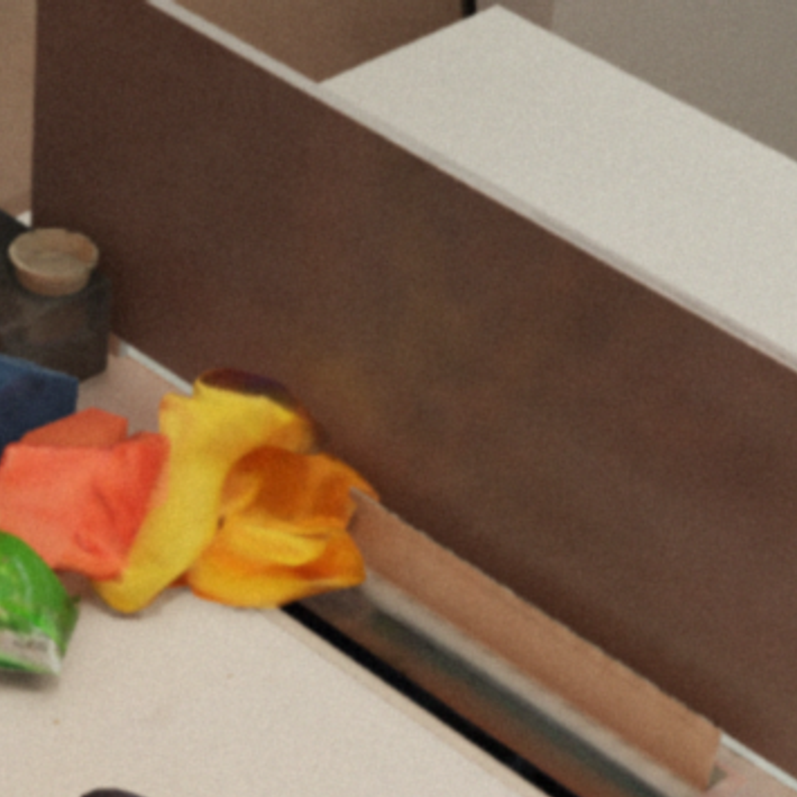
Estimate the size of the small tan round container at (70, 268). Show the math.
Physical size ~ 7.0 cm
Edges: (11, 262), (95, 262)
Size in the image = 95 - 11 = 84 px
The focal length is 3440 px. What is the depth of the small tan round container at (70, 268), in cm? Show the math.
Depth = focal length * physical size / size in the image = 3440 * 7.0 / 84 = 286.7 cm
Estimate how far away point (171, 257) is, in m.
2.75
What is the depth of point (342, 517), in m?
2.64
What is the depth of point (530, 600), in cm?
258.4
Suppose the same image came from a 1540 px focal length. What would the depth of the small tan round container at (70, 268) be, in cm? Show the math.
Depth = focal length * physical size / size in the image = 1540 * 7.0 / 84 = 128.3 cm
